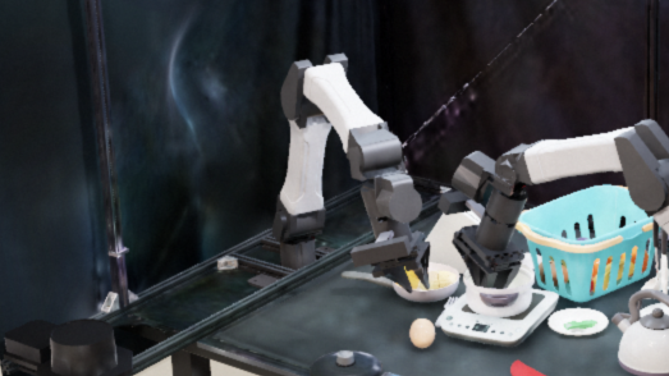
What depth does the camera see the kettle lid @ (658,317) at (feet)? Round it. Return JSON.
Answer: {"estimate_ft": 11}
Depth to the white toy kettle @ (653,352), please. Report lengths in feet. Round it. Return JSON.
Answer: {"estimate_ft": 11}
What's the depth to pixel (397,251) (feet)? Round it. Return JSON.
Answer: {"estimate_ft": 11}
Give me the range from the camera to the white pot @ (481,302). Report lengths in feet. Round it. Return JSON.
Answer: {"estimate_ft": 11}
How far is pixel (409,335) from where the picture was taken (feet)? Round it. Return JSON.
Answer: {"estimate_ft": 11}
What's the range from the camera to the square toy induction cooker @ (486,328) (feet)? Round it. Return JSON.
Answer: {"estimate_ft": 11}
What distance is the teal basket @ (580,264) from the camera at (feet)? Round it. Return JSON.
Answer: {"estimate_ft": 12}
